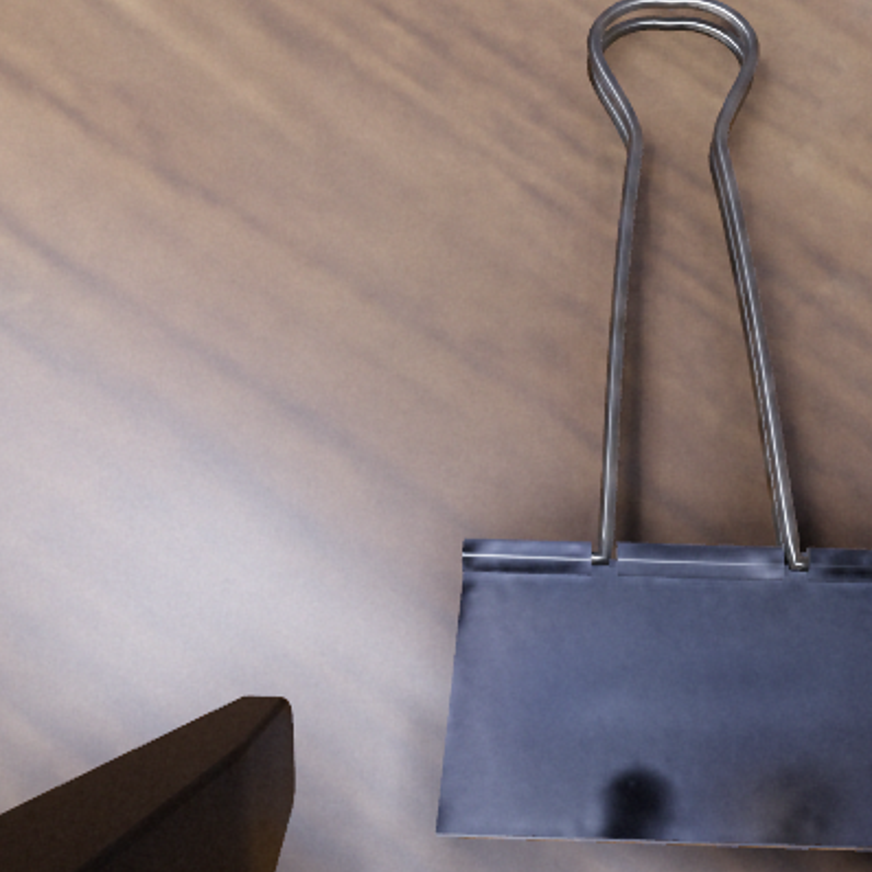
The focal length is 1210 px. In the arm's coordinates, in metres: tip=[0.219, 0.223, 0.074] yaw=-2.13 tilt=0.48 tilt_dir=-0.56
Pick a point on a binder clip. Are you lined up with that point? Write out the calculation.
Binder clip: at (772, 748)
Spot straight below the gripper: (678, 765)
Error right in the image ≈ 0.009 m
Error up in the image ≈ 0.002 m
Image right, in the arm's axes = (cos(yaw), sin(yaw)) = (cos(-2.13), sin(-2.13)) = (-0.531, -0.848)
Image up, in the arm's axes = (-sin(yaw), cos(yaw)) = (0.848, -0.531)
Move = error right × image right + error up × image up = 0.009 × (-0.531, -0.848) + 0.002 × (0.848, -0.531) = (-0.003, -0.009) m
Goal = tip + move = (0.219, 0.223) + (-0.003, -0.009) = (0.216, 0.214) m
Distance to move = √((-0.003)² + (-0.009)²) = 0.009 m
Lined up (within 0.02 m)? 0.009 < 0.02, so yes
